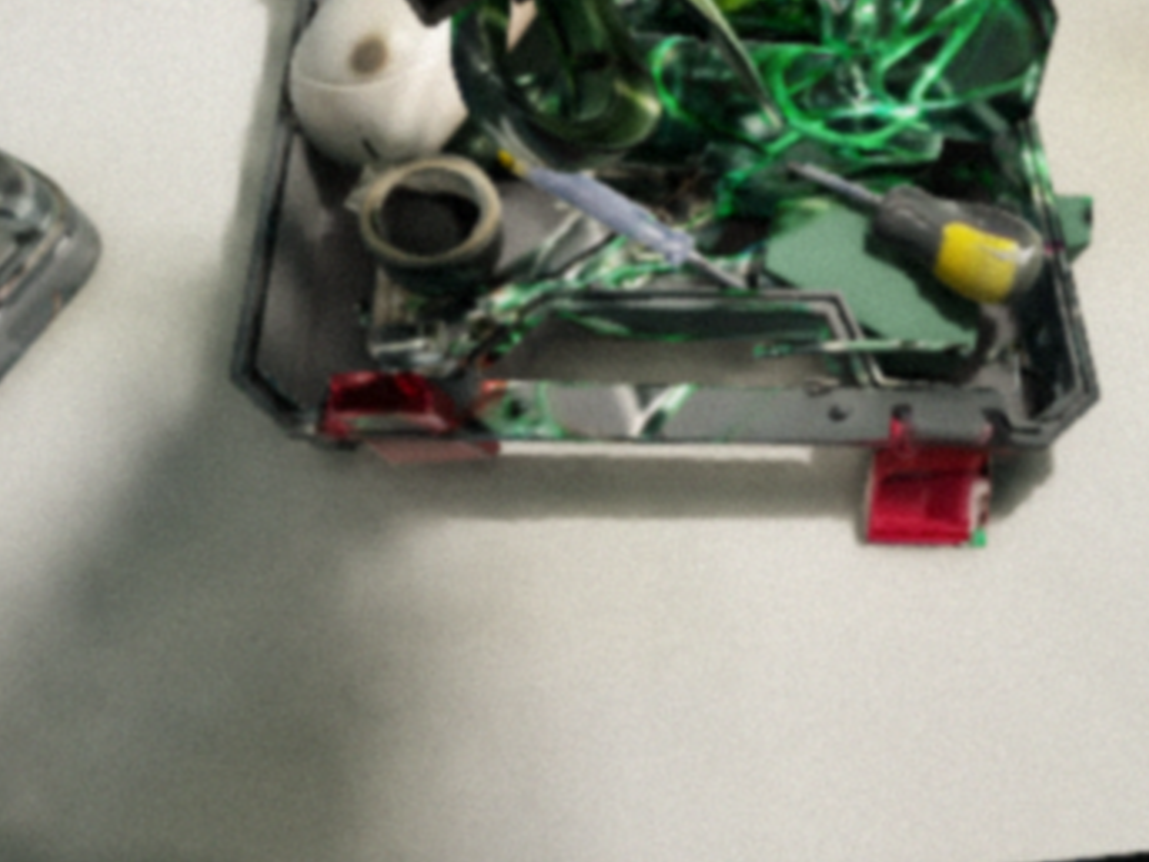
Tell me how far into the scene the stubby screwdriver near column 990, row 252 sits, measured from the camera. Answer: 348 millimetres
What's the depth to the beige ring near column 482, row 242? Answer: 369 millimetres
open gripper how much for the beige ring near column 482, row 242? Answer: 50 millimetres
